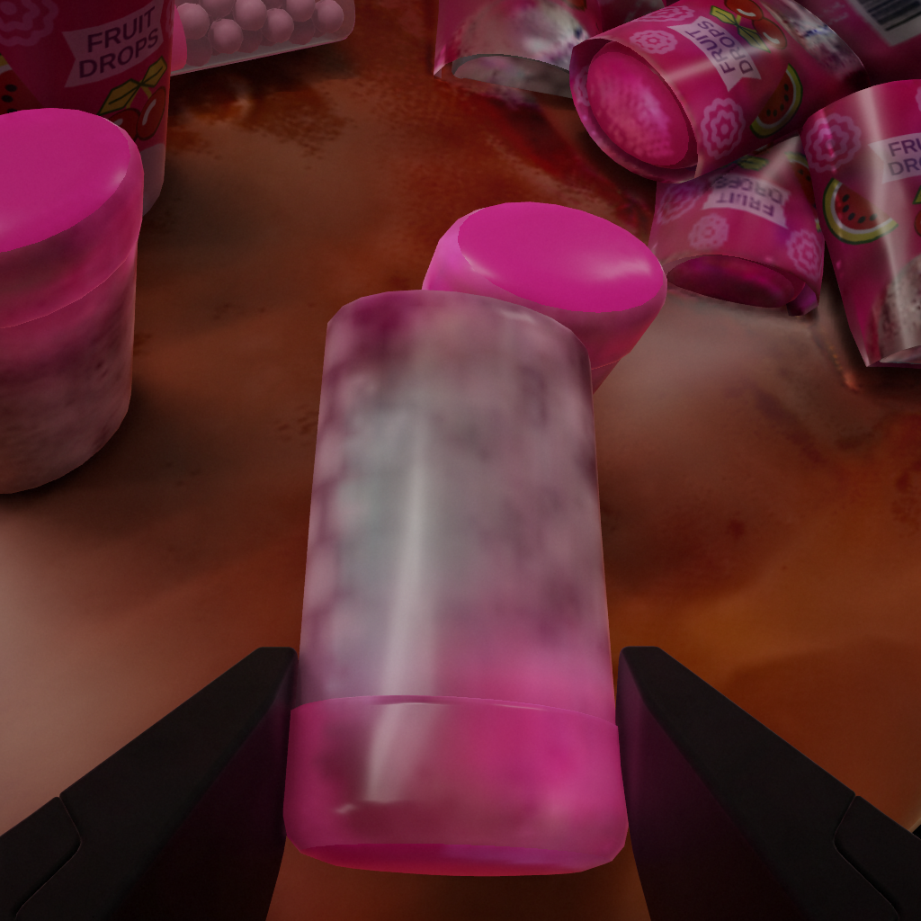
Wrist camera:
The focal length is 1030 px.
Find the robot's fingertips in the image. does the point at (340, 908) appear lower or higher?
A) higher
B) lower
B) lower

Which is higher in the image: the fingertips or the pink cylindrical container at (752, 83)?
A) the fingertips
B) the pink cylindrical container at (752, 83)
B) the pink cylindrical container at (752, 83)

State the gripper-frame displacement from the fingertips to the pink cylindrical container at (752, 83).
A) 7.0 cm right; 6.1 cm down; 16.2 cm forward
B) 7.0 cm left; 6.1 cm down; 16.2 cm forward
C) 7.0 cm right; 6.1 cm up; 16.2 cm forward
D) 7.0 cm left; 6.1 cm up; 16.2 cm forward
C) 7.0 cm right; 6.1 cm up; 16.2 cm forward

